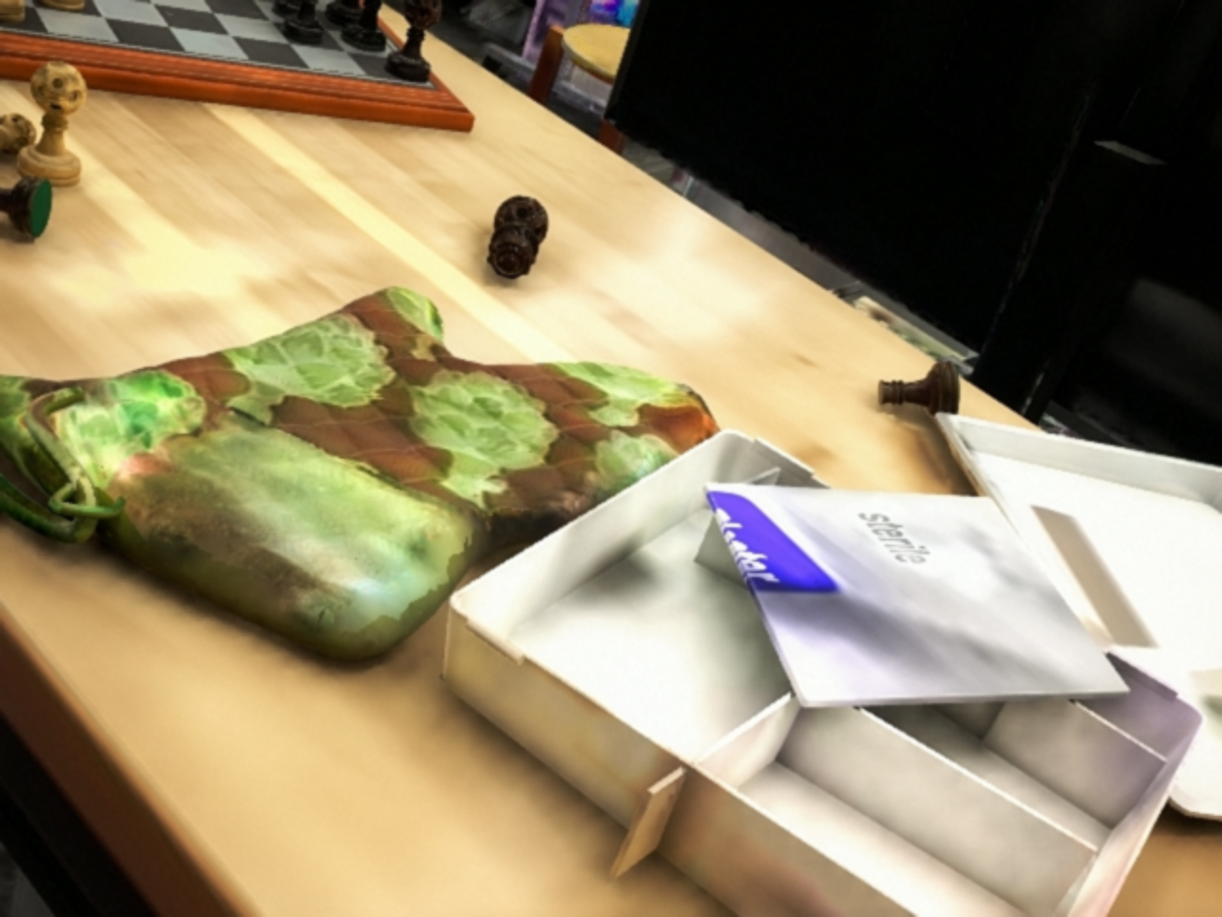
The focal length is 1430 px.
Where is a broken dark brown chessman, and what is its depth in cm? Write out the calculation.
Pixel: (944, 373)
Opposite edges: (895, 405), (960, 384)
Span in pixels = sqrt((960 - 895)^2 + (405 - 384)^2) = 68 px
Real span ≈ 3.8 cm
Distance = focal length * real span / span in pixels = 1430 * 3.8 / 68 = 79.9 cm
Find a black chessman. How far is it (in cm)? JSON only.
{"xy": [400, 67], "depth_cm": 94.5}
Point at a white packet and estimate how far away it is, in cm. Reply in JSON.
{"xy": [904, 604], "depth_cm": 54.6}
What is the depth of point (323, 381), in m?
0.59
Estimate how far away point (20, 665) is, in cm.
45.8
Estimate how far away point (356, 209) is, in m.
0.80
